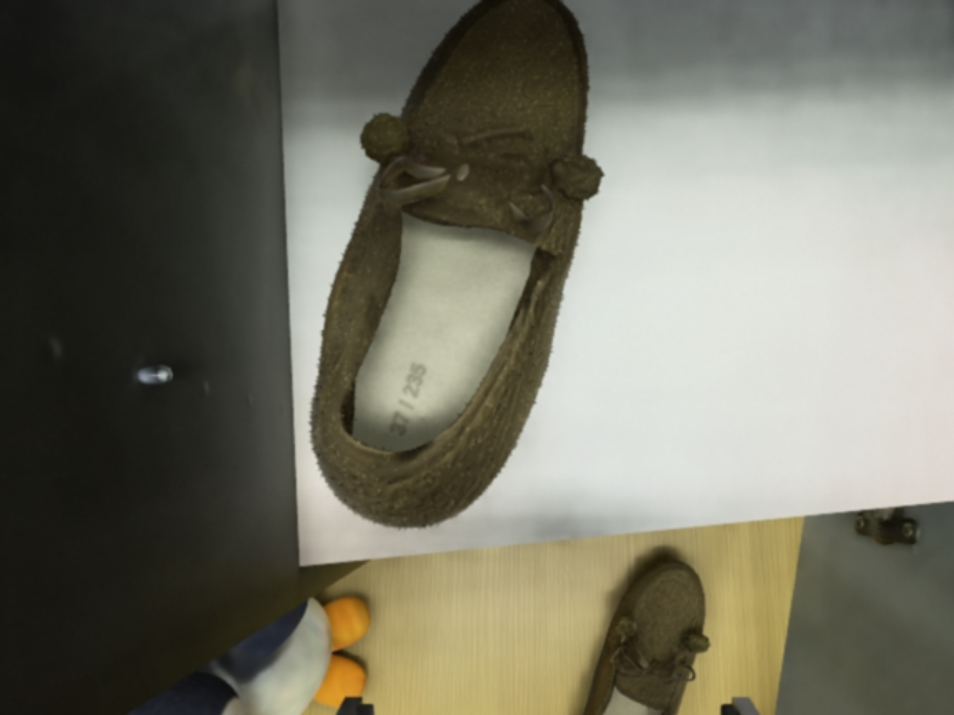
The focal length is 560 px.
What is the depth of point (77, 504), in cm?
13.3
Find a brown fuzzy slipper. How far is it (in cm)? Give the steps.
Pixel: (433, 379)
Endpoints: (350, 238), (564, 283)
Apparent size = sqrt((564 - 350)**2 + (283 - 238)**2) = 219 px
True size ~ 8.7 cm
Depth = focal length * true size / apparent size = 560 * 8.7 / 219 = 22.2 cm
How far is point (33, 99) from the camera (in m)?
0.131
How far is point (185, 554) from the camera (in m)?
0.173
